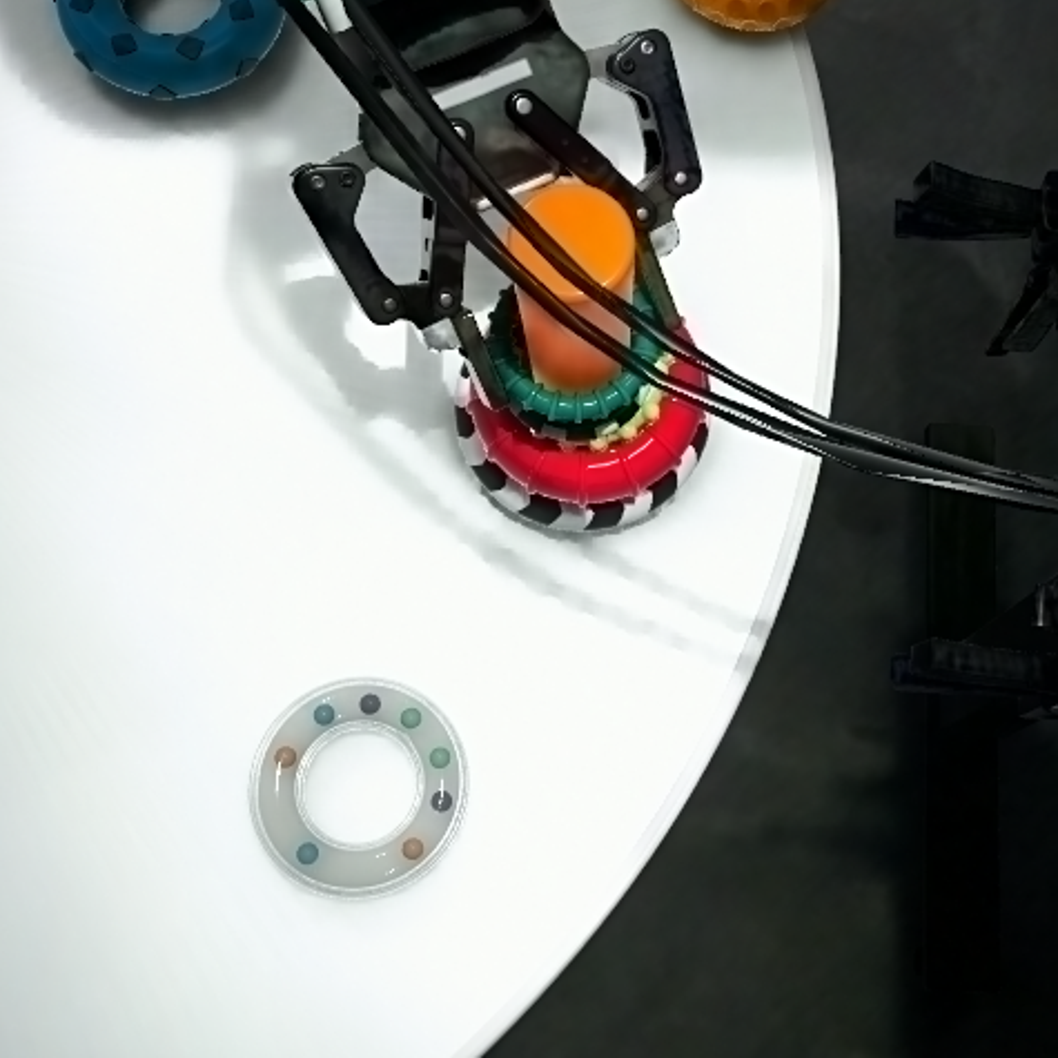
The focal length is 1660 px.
The green toy at (615,390) is how far from the camera (cm)? A rough figure will do.
60

Could you tell me the width of the clear ring at (350,711) (cm)? A rough figure will do.
8

Can you measure the clear ring at (350,711) to the blue ring at (252,5) (cm)? A rough figure will do.
31

